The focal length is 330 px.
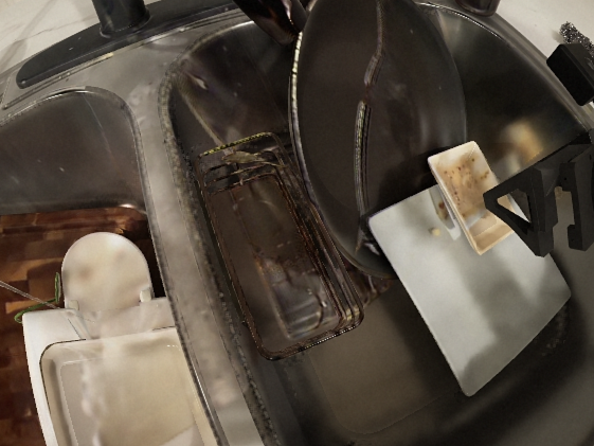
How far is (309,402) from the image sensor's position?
0.284m

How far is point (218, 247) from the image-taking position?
20.3 centimetres

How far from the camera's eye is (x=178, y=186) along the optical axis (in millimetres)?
182

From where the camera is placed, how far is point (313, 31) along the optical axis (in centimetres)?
25.4

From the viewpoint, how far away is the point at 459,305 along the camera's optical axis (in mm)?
293

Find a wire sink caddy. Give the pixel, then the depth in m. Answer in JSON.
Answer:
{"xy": [245, 220], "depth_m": 0.278}

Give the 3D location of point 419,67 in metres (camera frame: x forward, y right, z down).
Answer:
(0.360, 0.153, -0.192)

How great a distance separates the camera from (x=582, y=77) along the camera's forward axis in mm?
147

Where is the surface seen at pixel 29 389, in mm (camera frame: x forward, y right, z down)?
(181, -215, 135)

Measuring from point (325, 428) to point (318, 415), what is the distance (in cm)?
1.5

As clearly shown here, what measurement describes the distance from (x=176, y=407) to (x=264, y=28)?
29.9 centimetres

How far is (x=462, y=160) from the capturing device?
0.350 meters

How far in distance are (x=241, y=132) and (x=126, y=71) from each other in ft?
0.544

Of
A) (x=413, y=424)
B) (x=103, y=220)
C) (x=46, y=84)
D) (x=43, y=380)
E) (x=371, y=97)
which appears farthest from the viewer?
(x=371, y=97)

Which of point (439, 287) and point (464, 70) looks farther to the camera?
point (464, 70)

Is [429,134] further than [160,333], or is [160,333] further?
[429,134]

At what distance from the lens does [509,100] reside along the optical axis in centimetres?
31.3

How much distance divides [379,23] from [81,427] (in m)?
0.476
